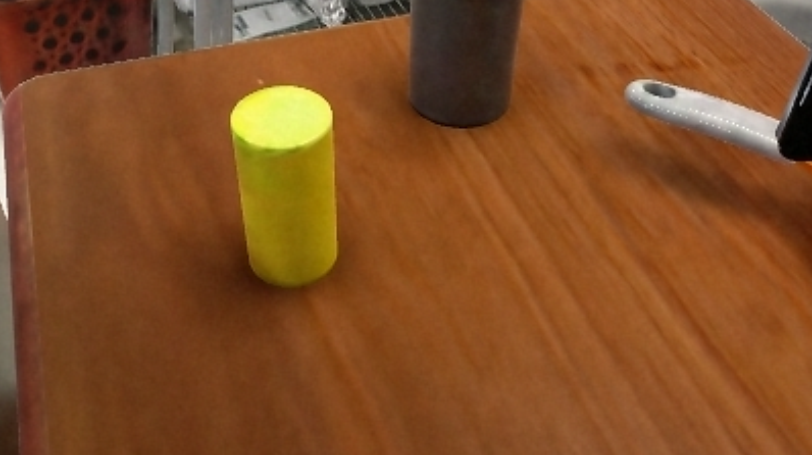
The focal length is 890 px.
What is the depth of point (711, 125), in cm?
32.0
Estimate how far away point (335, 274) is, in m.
0.30
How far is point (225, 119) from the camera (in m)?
0.36
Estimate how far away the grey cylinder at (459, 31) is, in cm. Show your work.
Physical span ≈ 4.1 cm
Endpoints: (410, 28), (518, 36)
Span in the image = sqrt((518 - 410)^2 + (36 - 28)^2) = 108 px
Distance = focal length * physical span / span in the image = 890 * 4.1 / 108 = 33.8 cm
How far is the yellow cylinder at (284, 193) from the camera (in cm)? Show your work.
Physical span ≈ 6.6 cm
Endpoints: (279, 86), (289, 287)
Span in the image = sqrt((289 - 279)^2 + (287 - 86)^2) = 201 px
Distance = focal length * physical span / span in the image = 890 * 6.6 / 201 = 29.2 cm
